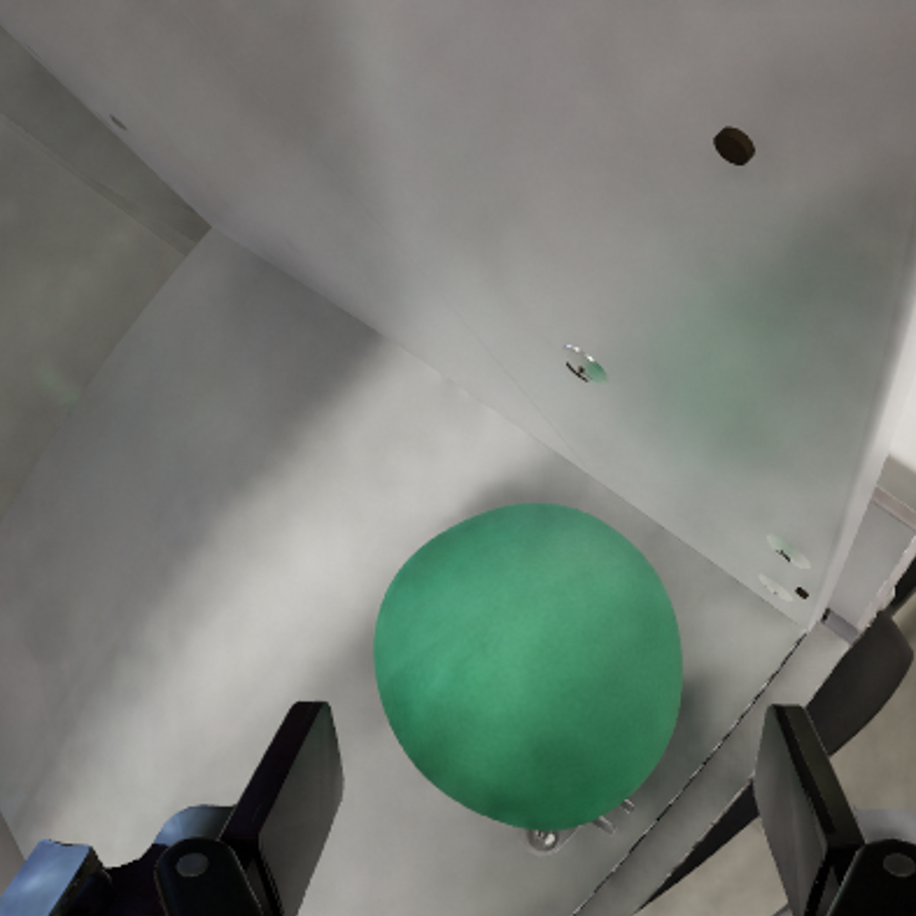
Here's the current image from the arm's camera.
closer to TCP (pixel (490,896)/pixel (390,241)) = Pixel (490,896)
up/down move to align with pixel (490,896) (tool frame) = 5.8 cm down
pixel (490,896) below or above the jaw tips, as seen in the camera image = Below
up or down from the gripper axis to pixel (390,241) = Up
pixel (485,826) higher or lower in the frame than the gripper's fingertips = Lower
